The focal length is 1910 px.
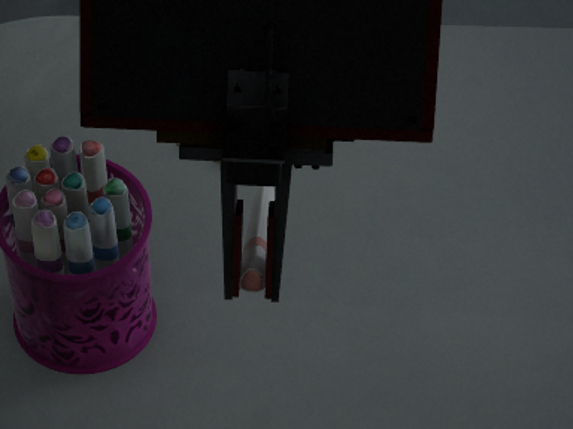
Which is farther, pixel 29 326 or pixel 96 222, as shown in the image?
pixel 29 326

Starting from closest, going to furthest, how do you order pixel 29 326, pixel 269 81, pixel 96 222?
pixel 269 81, pixel 96 222, pixel 29 326

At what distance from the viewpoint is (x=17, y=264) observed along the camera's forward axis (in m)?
1.01

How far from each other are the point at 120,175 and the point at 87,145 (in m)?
0.04

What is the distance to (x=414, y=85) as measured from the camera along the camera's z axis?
85.4 cm

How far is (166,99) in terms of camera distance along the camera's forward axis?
86.0cm

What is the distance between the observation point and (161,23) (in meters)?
0.85

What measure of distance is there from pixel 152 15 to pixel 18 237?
0.21 meters

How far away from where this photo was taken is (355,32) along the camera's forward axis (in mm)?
846

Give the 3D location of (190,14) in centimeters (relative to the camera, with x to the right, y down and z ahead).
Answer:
(-4.3, -8.9, 84.6)

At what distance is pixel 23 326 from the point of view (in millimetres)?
1075

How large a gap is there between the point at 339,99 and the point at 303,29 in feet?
0.12

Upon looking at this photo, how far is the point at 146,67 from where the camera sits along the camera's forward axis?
855 millimetres

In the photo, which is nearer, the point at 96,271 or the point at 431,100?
the point at 431,100

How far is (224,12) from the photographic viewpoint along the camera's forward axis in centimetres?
84.5

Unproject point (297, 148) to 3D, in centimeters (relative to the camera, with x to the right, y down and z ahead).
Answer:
(0.5, -3.0, 87.0)

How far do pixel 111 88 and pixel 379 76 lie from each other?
0.395ft
